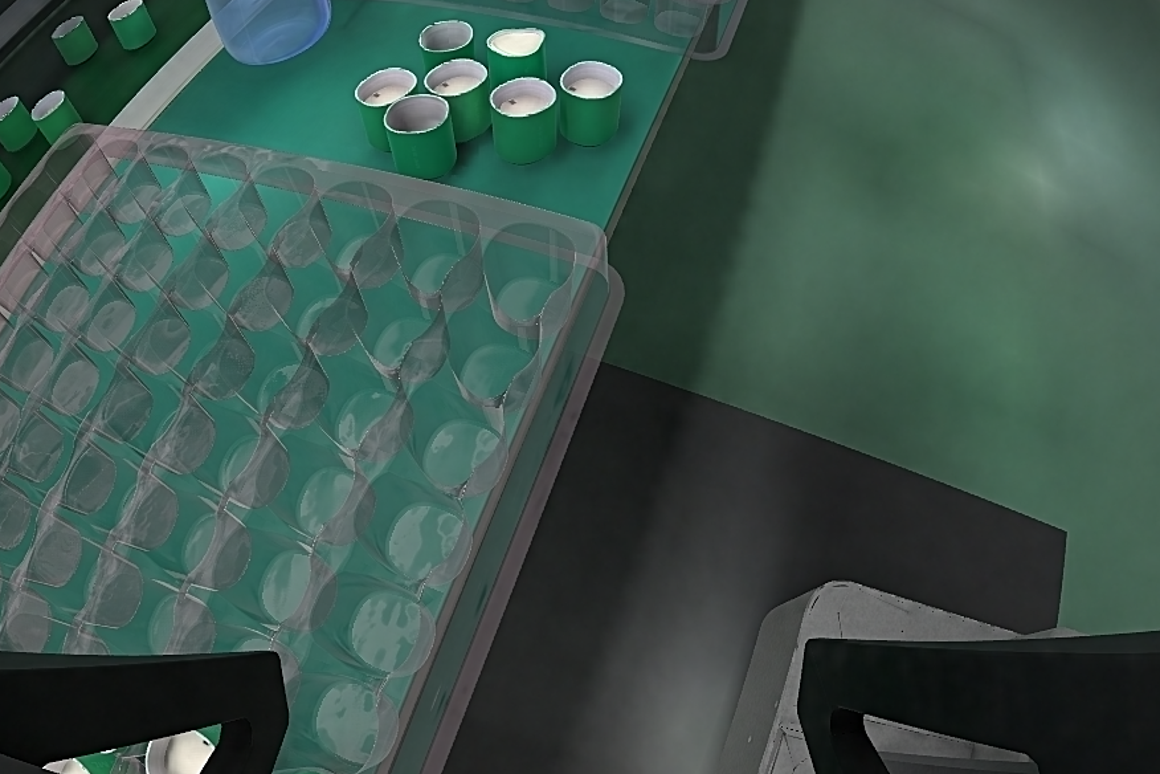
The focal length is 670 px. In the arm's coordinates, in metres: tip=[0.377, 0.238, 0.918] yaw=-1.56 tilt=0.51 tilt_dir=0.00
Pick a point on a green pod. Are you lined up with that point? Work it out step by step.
Green pod: at (522, 105)
Where the gripper would land: (556, 696)
Error right in the image ≈ -0.015 m
Error up in the image ≈ 0.258 m
Image right, in the arm's axes = (cos(yaw), sin(yaw)) = (cos(-1.56), sin(-1.56)) = (0.011, -1.000)
Image up, in the arm's axes = (-sin(yaw), cos(yaw)) = (1.000, 0.011)
Move = error right × image right + error up × image up = -0.015 × (0.011, -1.000) + 0.258 × (1.000, 0.011) = (0.258, 0.018) m
New position = tip + move = (0.377, 0.238) + (0.258, 0.018) = (0.635, 0.256) m
Length of the move = √(0.258² + 0.018²) = 0.259 m
Lined up (within 0.02 m)? 0.259 ≥ 0.02, so no
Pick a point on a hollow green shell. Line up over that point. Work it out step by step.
Hollow green shell: at (431, 134)
Where the gripper would land: (556, 696)
Error right in the image ≈ -0.055 m
Error up in the image ≈ 0.230 m
Image right, in the arm's axes = (cos(yaw), sin(yaw)) = (cos(-1.56), sin(-1.56)) = (0.011, -1.000)
Image up, in the arm's axes = (-sin(yaw), cos(yaw)) = (1.000, 0.011)
Move = error right × image right + error up × image up = -0.055 × (0.011, -1.000) + 0.230 × (1.000, 0.011) = (0.229, 0.058) m
New position = tip + move = (0.377, 0.238) + (0.229, 0.058) = (0.606, 0.296) m
Length of the move = √(0.229² + 0.058²) = 0.236 m
Already lined up (within 0.02 m)? 0.236 ≥ 0.02, so no
